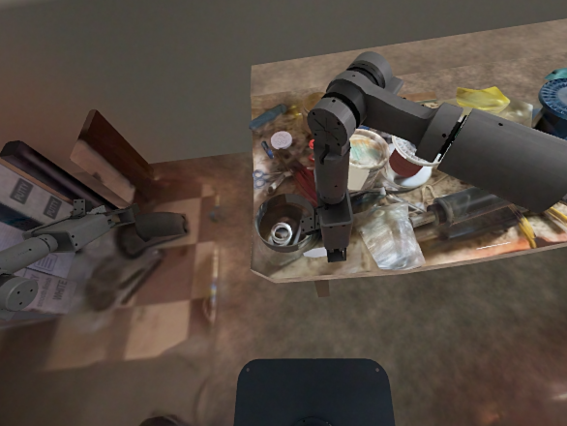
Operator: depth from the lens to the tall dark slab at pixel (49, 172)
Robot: Roughly 120.2 cm.
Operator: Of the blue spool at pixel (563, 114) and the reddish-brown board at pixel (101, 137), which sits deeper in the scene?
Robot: I'd go with the reddish-brown board.
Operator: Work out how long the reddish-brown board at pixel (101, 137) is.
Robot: It measures roughly 48.2 cm.
